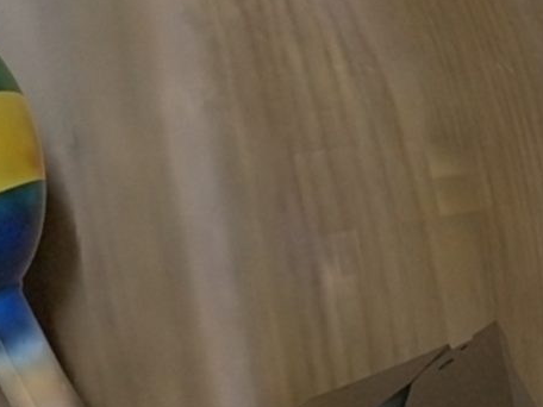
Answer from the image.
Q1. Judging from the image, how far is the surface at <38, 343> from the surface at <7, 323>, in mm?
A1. Around 9 mm.

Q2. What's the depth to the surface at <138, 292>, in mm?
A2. I'd estimate 153 mm.

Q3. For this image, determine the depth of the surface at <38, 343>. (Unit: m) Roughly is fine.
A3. It's about 0.12 m away.

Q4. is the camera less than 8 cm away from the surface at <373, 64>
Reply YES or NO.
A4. NO

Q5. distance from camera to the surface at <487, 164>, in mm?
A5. 195 mm, roughly.

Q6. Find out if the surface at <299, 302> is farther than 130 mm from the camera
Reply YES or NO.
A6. YES

